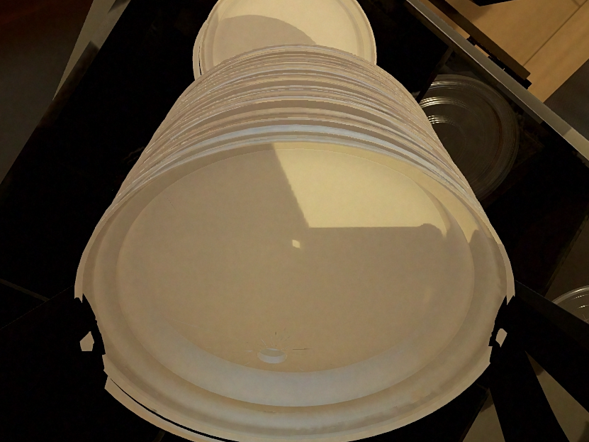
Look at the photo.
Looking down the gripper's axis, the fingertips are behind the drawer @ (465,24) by 26 cm.
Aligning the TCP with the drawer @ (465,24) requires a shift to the right.
